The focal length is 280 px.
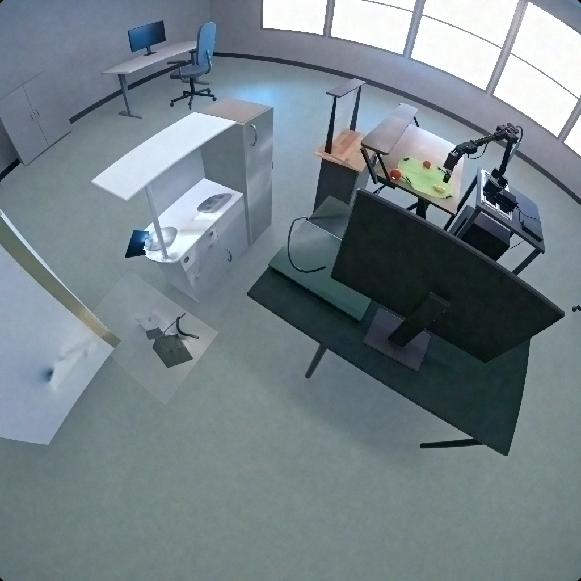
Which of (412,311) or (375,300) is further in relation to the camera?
(375,300)

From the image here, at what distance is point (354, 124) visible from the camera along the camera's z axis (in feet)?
5.144

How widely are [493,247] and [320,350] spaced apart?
1.355 m

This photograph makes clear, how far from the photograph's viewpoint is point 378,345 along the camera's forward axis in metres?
0.841

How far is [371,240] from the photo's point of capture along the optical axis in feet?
2.016

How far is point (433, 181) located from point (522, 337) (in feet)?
3.084

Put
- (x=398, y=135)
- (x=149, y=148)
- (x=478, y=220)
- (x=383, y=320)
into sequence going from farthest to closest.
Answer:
(x=478, y=220) → (x=398, y=135) → (x=149, y=148) → (x=383, y=320)

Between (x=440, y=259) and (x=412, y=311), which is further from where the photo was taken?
(x=412, y=311)

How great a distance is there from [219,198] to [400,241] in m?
1.088

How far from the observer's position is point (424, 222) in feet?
1.638

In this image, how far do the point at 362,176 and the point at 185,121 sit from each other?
3.477ft

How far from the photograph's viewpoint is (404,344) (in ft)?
2.695

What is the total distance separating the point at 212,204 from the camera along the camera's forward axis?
4.471ft

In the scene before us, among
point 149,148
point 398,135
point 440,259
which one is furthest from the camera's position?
point 398,135

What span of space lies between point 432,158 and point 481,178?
1.024 feet

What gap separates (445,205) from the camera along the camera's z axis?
3.639 ft

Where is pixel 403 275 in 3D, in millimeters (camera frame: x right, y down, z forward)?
(271, -36, 639)

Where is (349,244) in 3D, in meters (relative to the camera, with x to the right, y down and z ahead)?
(0.143, -0.110, 0.663)

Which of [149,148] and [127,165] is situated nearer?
[127,165]

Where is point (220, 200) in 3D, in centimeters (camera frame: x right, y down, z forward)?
(-36.4, -46.7, 138.0)

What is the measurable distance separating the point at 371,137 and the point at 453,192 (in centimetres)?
48.0

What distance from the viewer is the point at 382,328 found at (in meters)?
0.872

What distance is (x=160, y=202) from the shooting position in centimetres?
127.3
